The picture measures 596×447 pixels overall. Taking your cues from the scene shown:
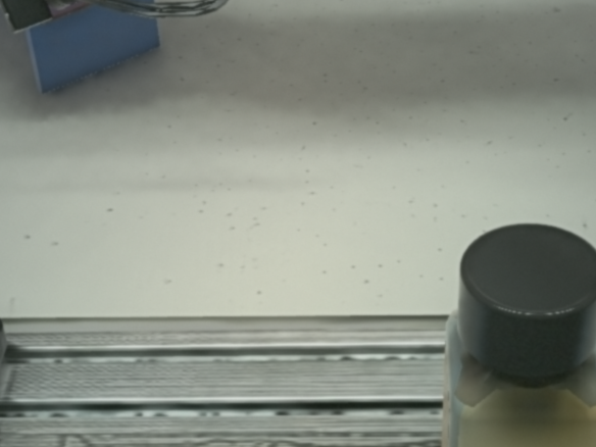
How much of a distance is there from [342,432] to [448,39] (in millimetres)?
295

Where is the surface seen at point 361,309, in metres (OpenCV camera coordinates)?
(0.026, 0.036, 0.534)

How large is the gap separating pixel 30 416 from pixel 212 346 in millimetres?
78

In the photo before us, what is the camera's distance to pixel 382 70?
0.68 metres

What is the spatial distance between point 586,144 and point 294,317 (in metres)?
0.18

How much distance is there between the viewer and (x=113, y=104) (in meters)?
0.67

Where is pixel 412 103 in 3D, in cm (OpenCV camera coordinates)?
(5.8, -6.0, 65.5)

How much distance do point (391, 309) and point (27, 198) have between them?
0.19m

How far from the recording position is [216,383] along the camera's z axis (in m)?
0.50

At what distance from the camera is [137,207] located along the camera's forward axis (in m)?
0.60

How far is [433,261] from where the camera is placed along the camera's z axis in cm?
55.6

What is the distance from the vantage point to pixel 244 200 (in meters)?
0.60

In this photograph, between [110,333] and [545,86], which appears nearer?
[110,333]

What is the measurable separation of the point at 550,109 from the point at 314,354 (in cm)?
20.3

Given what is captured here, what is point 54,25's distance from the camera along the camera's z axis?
0.66m

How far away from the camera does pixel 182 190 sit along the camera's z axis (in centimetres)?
60.6

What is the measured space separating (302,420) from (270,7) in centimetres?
32.6

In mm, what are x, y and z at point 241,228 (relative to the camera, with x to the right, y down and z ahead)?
(-26, 2, 581)

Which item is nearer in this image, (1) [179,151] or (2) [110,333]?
(2) [110,333]

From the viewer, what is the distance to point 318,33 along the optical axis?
28.16 inches
